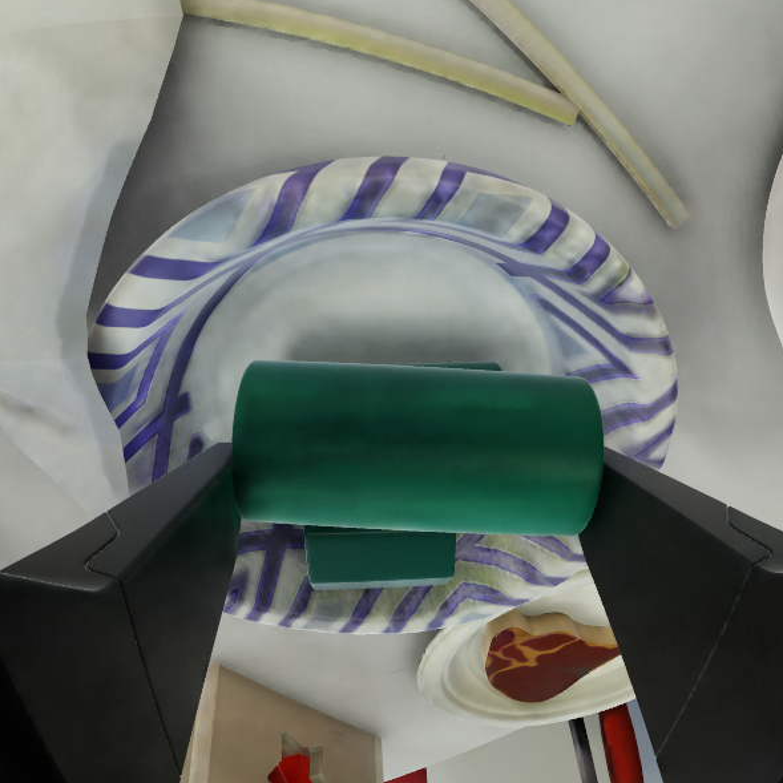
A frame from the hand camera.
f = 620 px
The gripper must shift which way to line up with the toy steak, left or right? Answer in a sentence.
Relative to the end effector, the toy steak falls on the right.
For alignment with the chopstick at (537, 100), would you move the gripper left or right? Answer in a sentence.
To center on the chopstick at (537, 100), the arm must translate right.
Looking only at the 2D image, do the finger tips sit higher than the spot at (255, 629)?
Yes.
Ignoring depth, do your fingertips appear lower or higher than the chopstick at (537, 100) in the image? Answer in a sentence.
The fingertips are lower in the image.
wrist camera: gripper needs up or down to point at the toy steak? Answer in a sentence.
In the camera picture, the vertical way to aim at the toy steak is down.
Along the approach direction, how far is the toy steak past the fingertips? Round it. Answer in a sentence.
Ignoring sideways offset, the toy steak is ahead of the fingertips along the gripper's pointing direction by 9 centimetres.
